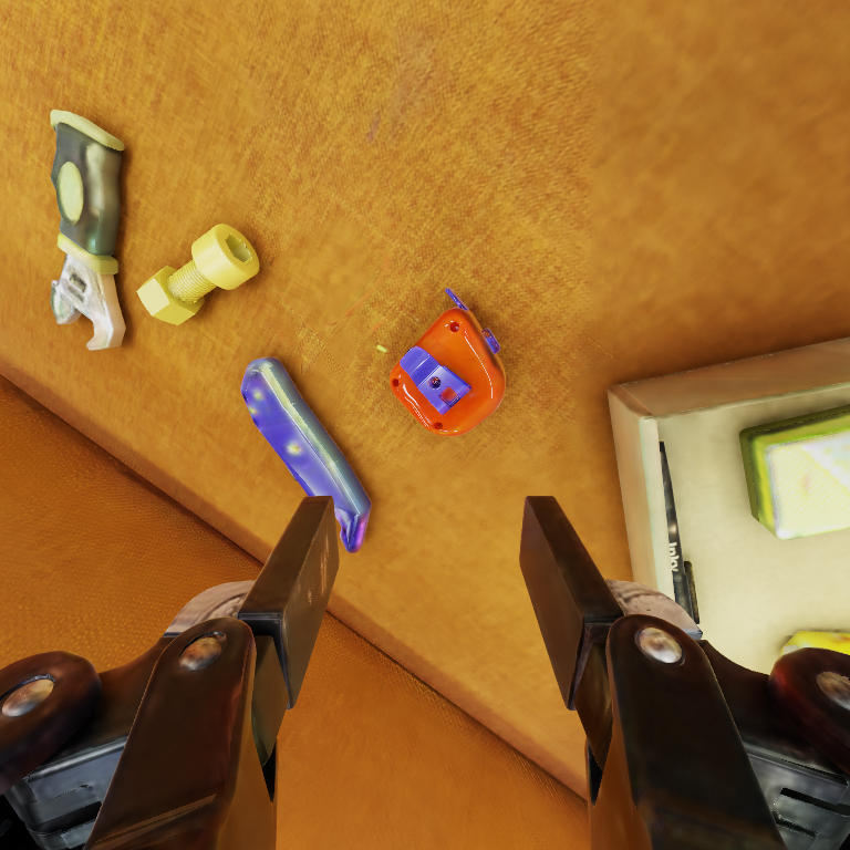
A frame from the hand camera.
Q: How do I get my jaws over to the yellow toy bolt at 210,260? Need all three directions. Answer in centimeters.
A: 11.0 cm to the left, then 7.3 cm up, then 12.5 cm forward
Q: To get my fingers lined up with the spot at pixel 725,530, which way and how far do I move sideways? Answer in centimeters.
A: 17.0 cm to the right
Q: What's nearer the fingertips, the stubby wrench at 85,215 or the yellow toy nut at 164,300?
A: The yellow toy nut
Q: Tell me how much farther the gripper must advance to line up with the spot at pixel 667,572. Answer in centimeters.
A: 5.4 cm
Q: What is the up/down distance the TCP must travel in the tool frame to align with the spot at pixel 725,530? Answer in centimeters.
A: 6.9 cm down
